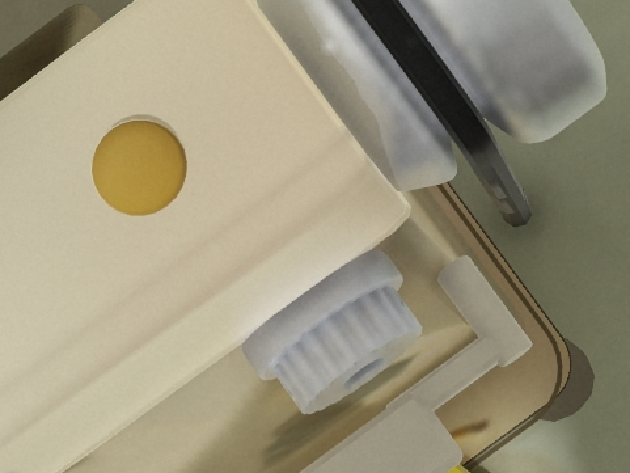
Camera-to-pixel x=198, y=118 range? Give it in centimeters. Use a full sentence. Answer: From the viewpoint of this photo, pixel x=198, y=118 is 68.7 centimeters away.
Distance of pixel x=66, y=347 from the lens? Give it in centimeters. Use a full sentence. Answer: The photo places pixel x=66, y=347 at a depth of 68.8 centimeters.
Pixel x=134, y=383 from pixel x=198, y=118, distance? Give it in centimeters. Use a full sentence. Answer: The actual distance between pixel x=134, y=383 and pixel x=198, y=118 is close to 7.7 centimeters.
